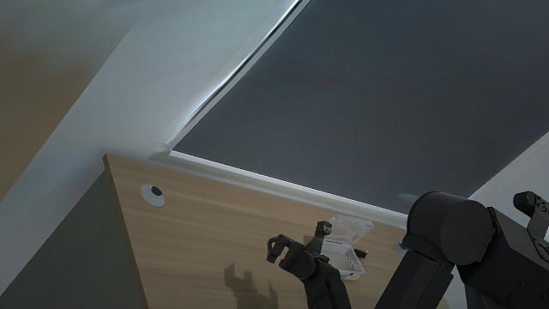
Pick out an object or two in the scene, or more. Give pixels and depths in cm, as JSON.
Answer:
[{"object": "grey disc", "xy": [154, 195], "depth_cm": 176.6}]

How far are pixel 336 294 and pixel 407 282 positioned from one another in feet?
0.666

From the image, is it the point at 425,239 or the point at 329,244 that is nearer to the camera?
the point at 425,239

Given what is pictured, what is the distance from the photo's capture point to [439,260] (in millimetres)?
1335

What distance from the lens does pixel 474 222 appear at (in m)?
1.351

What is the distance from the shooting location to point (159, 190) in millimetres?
1792

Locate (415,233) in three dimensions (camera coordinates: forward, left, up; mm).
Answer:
(1385, -263, -148)

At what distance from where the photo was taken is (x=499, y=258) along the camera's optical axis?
136.0 centimetres

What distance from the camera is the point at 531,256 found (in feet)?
4.540

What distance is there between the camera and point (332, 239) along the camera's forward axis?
6.847ft

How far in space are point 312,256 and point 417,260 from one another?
0.320 meters

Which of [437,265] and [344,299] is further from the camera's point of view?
[344,299]

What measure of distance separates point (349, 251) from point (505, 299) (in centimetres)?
74.3

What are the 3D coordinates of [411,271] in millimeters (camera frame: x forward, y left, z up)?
(1337, -246, -211)

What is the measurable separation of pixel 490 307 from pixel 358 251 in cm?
81.2

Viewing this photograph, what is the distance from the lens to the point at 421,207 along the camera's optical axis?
1.384 meters

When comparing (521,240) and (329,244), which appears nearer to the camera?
(521,240)

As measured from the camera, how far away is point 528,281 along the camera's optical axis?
1.409 meters
